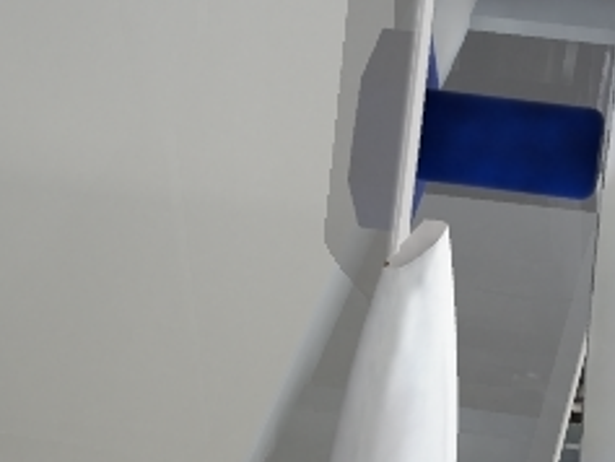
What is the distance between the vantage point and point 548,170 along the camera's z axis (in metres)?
0.467

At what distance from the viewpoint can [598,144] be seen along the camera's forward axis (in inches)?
18.36

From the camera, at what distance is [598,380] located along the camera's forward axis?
0.392 metres

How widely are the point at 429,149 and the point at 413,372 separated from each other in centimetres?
30.2

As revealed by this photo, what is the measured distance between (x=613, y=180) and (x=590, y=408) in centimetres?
5.7

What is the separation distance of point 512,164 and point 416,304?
0.303 metres

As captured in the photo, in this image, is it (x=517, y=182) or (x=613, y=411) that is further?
(x=517, y=182)

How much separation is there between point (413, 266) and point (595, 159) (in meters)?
0.306

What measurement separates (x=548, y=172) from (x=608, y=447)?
3.39 inches

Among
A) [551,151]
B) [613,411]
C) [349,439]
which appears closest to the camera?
[349,439]

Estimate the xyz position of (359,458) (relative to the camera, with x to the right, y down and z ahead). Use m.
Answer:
(0.005, 0.020, 0.173)

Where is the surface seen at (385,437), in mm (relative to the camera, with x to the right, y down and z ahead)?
(7, 18, 174)

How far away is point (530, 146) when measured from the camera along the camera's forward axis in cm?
46.7

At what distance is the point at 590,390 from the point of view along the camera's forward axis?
0.394 meters

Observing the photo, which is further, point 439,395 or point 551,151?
point 551,151

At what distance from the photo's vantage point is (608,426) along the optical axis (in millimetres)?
401

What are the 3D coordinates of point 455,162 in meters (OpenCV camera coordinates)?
(0.036, -0.017, 0.472)

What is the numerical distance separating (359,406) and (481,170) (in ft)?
1.003

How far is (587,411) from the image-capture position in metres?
0.398

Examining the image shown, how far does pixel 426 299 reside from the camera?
0.171 m

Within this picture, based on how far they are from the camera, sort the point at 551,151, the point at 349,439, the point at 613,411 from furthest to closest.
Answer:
the point at 551,151, the point at 613,411, the point at 349,439

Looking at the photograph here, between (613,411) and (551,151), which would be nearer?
(613,411)

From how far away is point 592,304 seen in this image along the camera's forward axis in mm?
379
